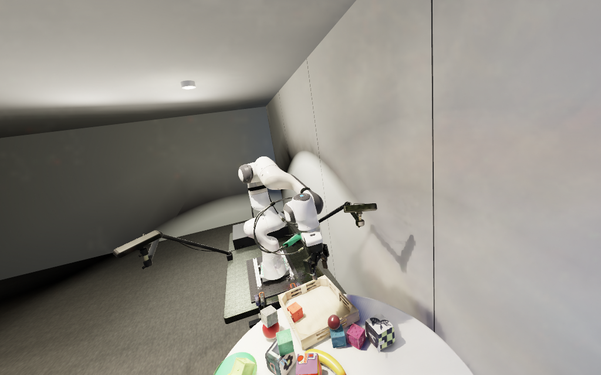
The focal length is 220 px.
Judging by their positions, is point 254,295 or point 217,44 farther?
point 217,44

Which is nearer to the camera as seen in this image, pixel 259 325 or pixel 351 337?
pixel 351 337

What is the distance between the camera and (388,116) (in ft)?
4.230

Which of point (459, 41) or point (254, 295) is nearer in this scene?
point (459, 41)

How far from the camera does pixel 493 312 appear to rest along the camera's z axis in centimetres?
93.2

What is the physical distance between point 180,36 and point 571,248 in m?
2.127

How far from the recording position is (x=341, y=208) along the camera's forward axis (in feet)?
5.056

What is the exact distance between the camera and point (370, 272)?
1.926 meters

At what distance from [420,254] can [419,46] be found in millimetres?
1073

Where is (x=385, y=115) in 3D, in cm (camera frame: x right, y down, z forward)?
(50.7, -42.6, 131.2)

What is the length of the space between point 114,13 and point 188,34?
0.397 meters

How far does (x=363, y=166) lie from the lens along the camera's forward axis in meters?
1.672

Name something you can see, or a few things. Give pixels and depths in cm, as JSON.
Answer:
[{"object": "grey toy block", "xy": [268, 315], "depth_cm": 91.9}, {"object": "green toy block", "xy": [287, 343], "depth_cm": 78.7}, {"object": "wooden box", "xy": [314, 309], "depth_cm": 106.9}, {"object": "blue toy block", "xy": [337, 333], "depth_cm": 87.3}]

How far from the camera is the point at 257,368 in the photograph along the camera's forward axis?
0.840 m

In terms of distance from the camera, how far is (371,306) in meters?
1.037

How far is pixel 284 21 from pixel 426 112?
3.639 feet

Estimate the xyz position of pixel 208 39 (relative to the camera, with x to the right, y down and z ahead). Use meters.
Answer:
(-0.644, -1.039, 1.551)

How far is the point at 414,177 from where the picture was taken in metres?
1.202
